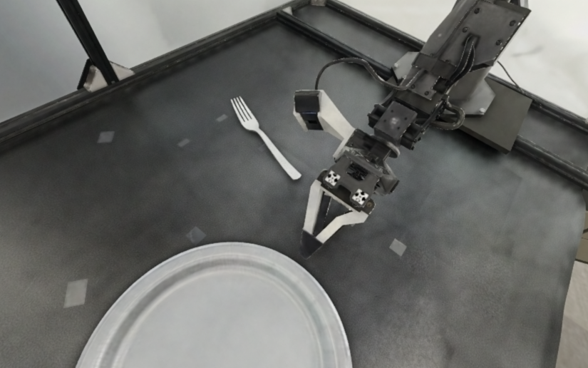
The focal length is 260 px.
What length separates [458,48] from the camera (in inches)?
10.12

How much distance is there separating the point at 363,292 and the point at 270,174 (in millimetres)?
214

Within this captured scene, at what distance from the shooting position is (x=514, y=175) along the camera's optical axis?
46.5cm

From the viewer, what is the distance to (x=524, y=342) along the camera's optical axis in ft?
1.014

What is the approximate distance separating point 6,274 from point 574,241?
0.764 metres

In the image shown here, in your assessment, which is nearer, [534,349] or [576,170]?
[534,349]

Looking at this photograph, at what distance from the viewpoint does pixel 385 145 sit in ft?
0.939

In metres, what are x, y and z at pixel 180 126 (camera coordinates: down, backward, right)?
(-0.095, -0.446, -0.189)

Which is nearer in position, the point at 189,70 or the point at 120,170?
the point at 120,170

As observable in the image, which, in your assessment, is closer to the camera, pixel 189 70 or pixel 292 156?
pixel 292 156

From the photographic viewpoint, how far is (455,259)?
14.24 inches

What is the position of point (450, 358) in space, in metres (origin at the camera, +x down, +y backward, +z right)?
(0.201, -0.292, 0.180)

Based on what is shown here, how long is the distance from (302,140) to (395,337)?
316 mm

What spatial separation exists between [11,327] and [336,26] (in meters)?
0.807

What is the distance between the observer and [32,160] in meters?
0.381

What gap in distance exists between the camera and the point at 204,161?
1.349 feet

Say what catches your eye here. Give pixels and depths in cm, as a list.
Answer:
- fork [286, 166]: 41.7 cm

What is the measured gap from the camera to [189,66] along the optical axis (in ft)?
1.762
